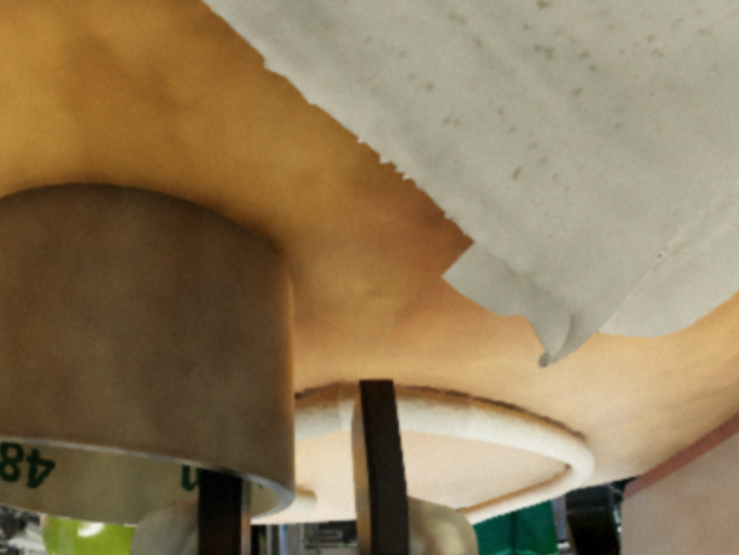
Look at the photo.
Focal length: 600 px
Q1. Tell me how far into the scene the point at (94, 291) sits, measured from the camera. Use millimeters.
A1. About 89 mm

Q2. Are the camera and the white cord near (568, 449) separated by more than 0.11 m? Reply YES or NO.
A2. YES

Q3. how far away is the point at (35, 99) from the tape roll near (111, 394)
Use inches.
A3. About 1.9 in

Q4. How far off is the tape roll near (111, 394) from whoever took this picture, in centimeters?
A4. About 8.2 cm

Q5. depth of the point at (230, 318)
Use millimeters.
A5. About 102 mm

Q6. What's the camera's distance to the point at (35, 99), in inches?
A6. About 3.2 in

